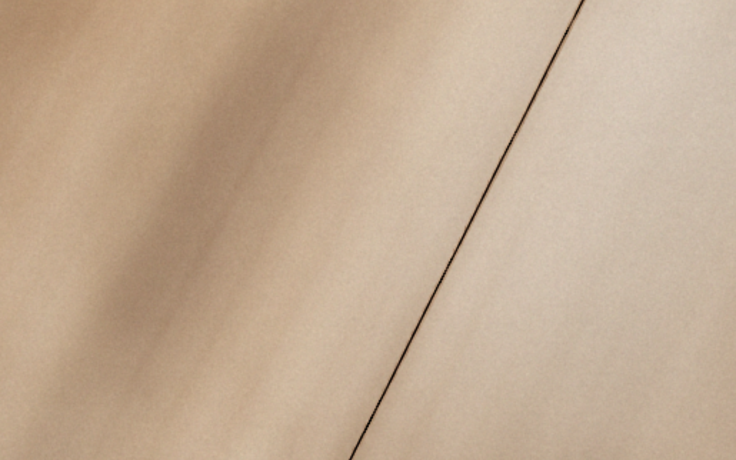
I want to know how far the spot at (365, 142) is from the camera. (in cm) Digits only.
13.2
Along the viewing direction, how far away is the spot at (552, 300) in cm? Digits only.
13.0
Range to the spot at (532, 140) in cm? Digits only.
13.2
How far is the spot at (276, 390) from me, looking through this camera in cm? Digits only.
12.9
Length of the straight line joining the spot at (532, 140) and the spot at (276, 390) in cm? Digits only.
5.1
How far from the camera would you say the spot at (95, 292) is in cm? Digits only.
13.0
